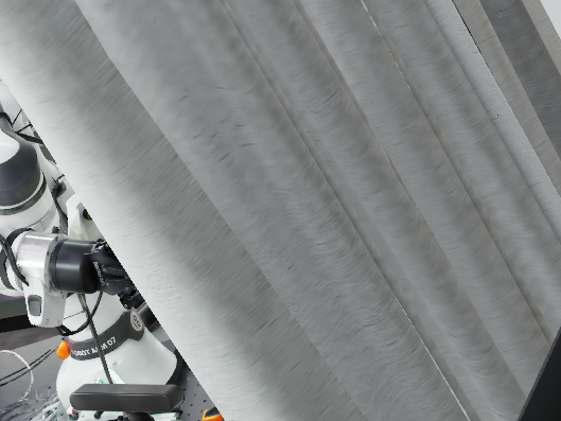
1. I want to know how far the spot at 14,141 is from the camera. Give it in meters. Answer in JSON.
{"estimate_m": 4.60}
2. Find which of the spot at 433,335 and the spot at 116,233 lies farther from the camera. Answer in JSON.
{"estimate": "spot at 433,335"}
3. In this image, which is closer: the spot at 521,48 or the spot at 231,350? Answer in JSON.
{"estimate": "spot at 231,350"}
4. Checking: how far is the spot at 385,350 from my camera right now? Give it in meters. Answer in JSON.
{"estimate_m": 4.81}
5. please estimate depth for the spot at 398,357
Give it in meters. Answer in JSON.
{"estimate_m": 4.82}
